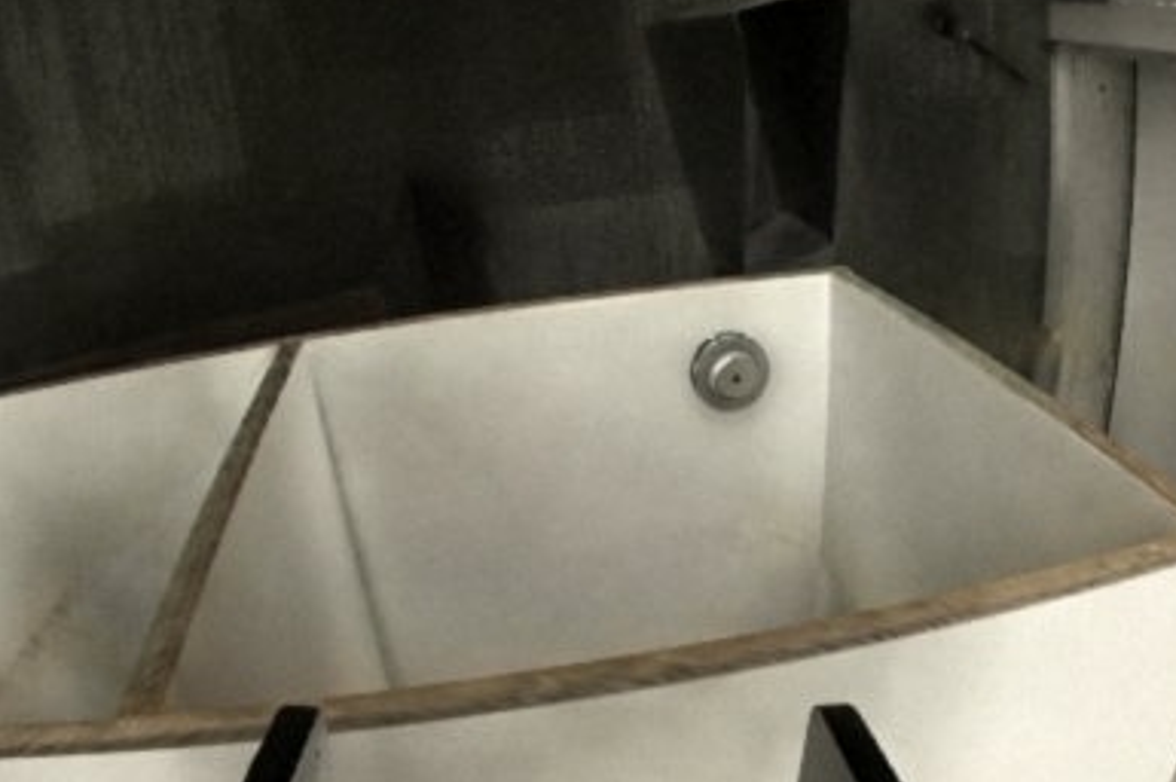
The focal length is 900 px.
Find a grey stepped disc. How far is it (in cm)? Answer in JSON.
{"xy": [719, 358], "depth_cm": 47.3}
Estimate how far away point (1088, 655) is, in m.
0.207
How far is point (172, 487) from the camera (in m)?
0.480
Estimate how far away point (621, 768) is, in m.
0.200
